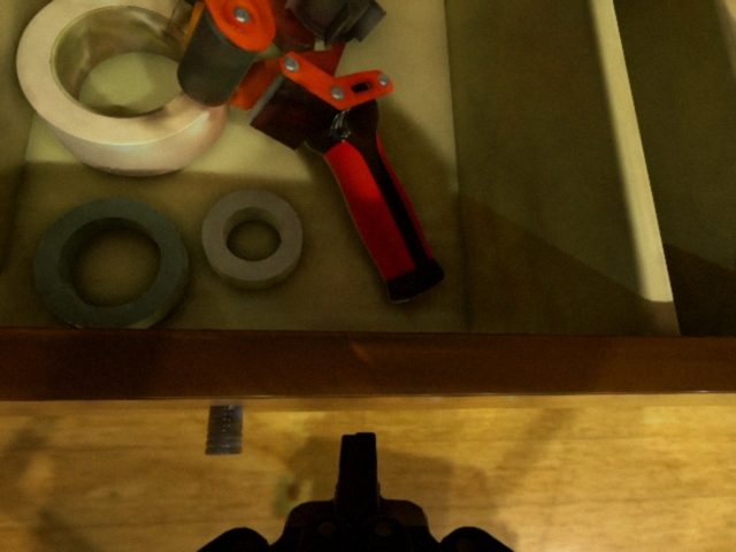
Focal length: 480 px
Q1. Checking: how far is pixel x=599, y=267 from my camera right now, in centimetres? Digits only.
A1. 18.8

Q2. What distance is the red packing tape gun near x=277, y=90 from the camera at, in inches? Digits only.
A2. 10.2

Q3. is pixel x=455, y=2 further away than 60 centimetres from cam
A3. No.

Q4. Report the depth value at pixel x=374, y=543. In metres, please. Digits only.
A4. 0.109

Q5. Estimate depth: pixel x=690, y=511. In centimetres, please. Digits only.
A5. 112.5

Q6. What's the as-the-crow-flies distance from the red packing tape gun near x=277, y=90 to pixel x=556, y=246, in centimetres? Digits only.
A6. 16.4

